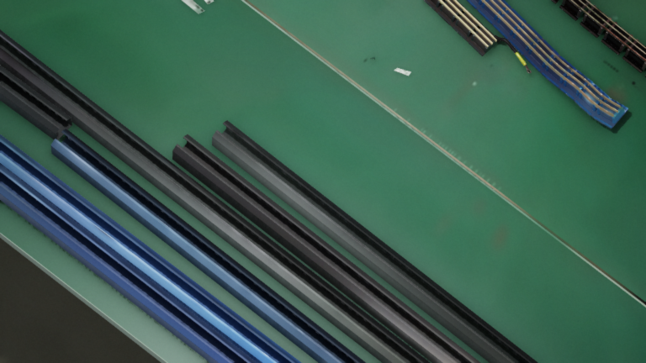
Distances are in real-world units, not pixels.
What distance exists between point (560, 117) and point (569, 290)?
33.7 cm

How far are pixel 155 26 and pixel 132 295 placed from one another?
0.541 metres

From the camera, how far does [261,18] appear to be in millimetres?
4674

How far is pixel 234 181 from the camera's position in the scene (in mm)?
4555

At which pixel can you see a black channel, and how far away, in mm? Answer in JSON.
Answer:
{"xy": [410, 285], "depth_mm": 4455}

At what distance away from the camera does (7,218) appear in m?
4.507

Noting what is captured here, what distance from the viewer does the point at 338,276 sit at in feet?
14.614

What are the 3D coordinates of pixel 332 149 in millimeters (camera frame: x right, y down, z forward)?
(18, -59, 4591)

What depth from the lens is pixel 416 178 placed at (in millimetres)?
4581

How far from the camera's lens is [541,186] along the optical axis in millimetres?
4591

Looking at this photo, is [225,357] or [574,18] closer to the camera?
[225,357]

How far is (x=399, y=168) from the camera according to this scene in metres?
4.586

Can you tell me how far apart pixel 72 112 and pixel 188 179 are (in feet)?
0.813

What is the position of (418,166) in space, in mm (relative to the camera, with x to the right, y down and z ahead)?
(175, -27, 4589)

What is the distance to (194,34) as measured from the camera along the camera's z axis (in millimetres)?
4655

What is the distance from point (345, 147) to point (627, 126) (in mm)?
528

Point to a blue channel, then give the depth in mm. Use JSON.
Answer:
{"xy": [171, 317], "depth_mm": 4408}
